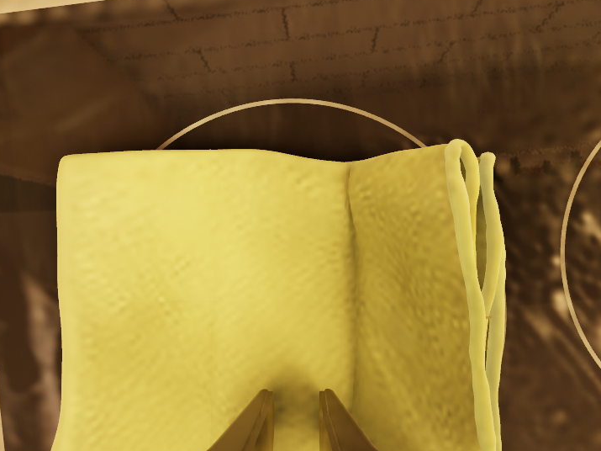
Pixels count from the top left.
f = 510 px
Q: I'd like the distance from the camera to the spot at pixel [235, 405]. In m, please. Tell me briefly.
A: 0.120 m, roughly.
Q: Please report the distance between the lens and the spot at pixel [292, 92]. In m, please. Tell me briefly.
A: The camera is 0.131 m from the spot at pixel [292, 92].
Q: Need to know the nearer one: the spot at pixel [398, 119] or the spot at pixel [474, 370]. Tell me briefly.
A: Going with the spot at pixel [474, 370].
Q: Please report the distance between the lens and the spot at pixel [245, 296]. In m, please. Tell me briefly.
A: I'd say 0.121 m.
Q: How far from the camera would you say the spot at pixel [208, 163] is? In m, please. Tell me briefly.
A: Around 0.119 m.
